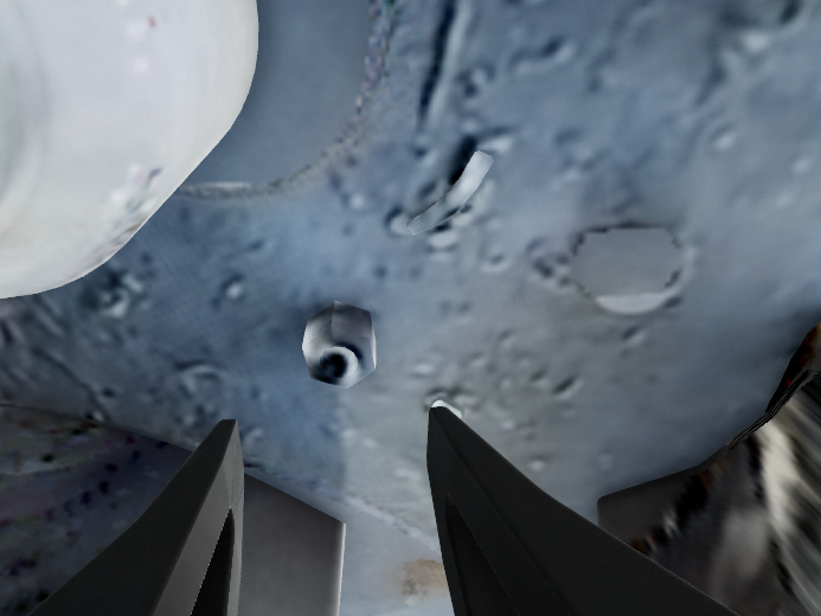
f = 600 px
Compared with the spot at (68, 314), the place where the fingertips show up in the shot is lower.
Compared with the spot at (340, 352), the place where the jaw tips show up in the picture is lower.
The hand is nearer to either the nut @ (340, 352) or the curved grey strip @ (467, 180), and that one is the nut.
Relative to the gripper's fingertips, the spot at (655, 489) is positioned 8.3 cm to the right, 4.2 cm down and 2.2 cm forward.
